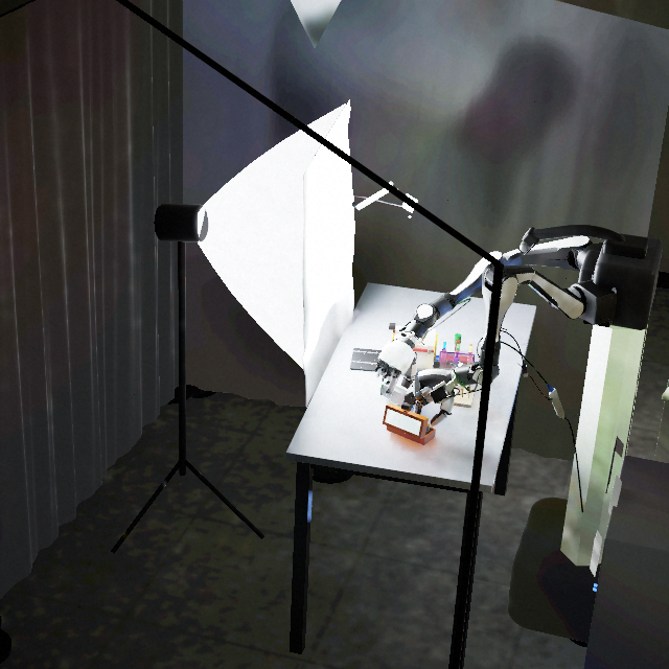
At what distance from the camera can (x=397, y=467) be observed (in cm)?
399.8

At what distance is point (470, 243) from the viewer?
328.8 cm

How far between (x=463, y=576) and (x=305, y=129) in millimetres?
1244

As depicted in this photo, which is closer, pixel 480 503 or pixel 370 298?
pixel 480 503

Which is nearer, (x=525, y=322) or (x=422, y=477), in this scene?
(x=422, y=477)

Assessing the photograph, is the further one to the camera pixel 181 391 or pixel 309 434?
pixel 181 391

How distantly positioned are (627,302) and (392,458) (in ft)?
2.63

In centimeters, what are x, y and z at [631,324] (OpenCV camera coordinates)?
(85.2, -2.8, 407.7)

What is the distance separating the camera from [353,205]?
463.9 cm

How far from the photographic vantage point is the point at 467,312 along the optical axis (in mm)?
4896

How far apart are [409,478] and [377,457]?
0.378 feet

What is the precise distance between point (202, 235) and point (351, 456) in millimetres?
909

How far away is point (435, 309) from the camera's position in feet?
14.16

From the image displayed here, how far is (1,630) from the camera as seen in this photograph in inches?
173.92

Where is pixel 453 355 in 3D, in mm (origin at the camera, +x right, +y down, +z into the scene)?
(378, 68, 4530)

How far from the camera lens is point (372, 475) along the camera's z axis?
406.9cm

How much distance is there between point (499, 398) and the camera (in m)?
4.37
